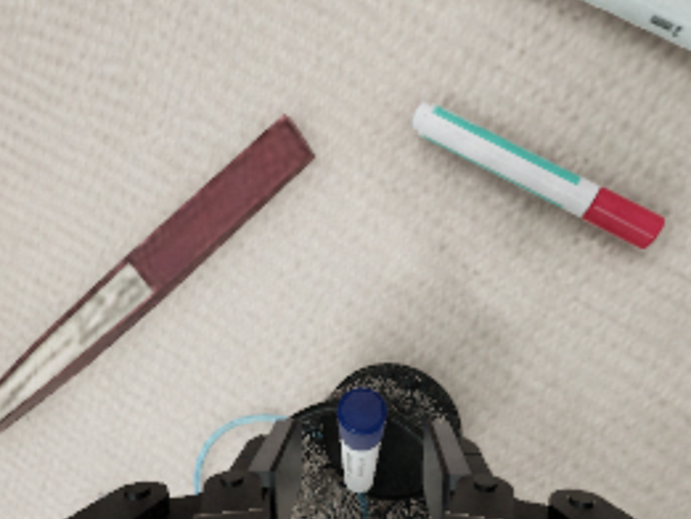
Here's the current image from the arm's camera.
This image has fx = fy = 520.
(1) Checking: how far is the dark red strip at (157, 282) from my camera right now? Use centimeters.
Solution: ~33.6 cm
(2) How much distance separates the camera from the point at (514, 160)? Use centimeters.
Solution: ~26.7 cm
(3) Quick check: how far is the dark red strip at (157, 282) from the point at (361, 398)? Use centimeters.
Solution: ~20.6 cm
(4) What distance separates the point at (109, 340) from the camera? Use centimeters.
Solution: ~35.6 cm
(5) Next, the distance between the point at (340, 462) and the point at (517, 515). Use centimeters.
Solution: ~21.7 cm
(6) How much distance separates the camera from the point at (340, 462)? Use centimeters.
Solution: ~30.0 cm
